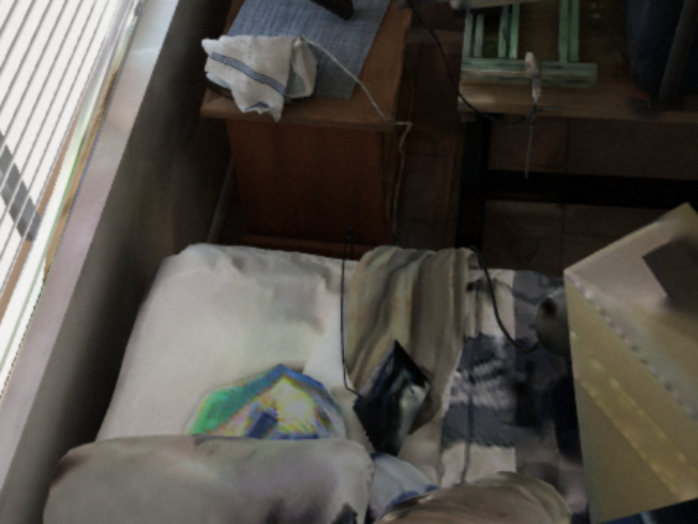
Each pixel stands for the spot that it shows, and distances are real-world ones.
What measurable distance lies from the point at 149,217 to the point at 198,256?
10.19 inches

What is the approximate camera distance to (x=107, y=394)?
2.195 m

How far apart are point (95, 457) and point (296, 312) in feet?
1.768

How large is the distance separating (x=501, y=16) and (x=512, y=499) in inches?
43.92

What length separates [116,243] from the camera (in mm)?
2155

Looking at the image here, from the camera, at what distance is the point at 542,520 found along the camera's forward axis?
1.563 meters

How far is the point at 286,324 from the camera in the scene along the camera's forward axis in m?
2.043

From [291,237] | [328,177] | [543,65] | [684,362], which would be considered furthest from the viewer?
[291,237]

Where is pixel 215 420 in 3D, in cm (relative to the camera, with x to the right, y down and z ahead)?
(-23.6, 28.1, 191.6)

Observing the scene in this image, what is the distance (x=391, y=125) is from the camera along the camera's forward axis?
90.93 inches

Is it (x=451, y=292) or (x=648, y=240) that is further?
(x=451, y=292)

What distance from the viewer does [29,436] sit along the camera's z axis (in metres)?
1.829

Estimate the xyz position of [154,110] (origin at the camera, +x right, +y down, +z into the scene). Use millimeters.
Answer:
(-415, -323, 2307)

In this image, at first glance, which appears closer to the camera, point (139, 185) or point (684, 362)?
point (684, 362)

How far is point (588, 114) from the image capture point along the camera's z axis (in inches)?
86.23

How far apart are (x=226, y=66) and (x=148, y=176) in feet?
0.940

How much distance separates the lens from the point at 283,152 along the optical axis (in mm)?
2495

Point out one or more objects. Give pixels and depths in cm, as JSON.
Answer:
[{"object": "white towel", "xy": [240, 65], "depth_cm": 228.5}]
